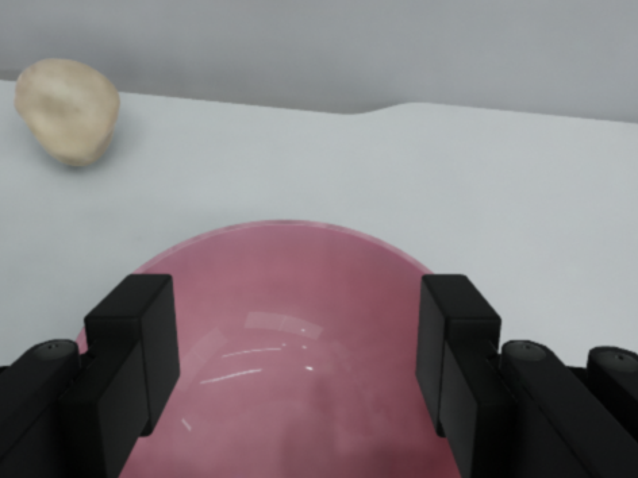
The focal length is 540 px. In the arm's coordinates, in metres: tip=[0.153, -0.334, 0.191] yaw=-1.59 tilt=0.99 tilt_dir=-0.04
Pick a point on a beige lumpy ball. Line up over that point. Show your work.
Beige lumpy ball: at (49, 87)
Going straight down, the gripper lands: below the picture
Offset right in the picture ≈ -0.149 m
Offset up in the picture ≈ 0.226 m
Picture right, in the arm's axes = (cos(yaw), sin(yaw)) = (cos(-1.59), sin(-1.59)) = (-0.019, -1.000)
Picture up, in the arm's axes = (-sin(yaw), cos(yaw)) = (1.000, -0.019)
Move = offset right × picture right + offset up × picture up = -0.149 × (-0.019, -1.000) + 0.226 × (1.000, -0.019) = (0.229, 0.145) m
Target = tip + move = (0.153, -0.334) + (0.229, 0.145) = (0.382, -0.189) m
Length of the move = √(0.229² + 0.145²) = 0.271 m
Lined up already (within 0.02 m)? 0.271 ≥ 0.02, so no
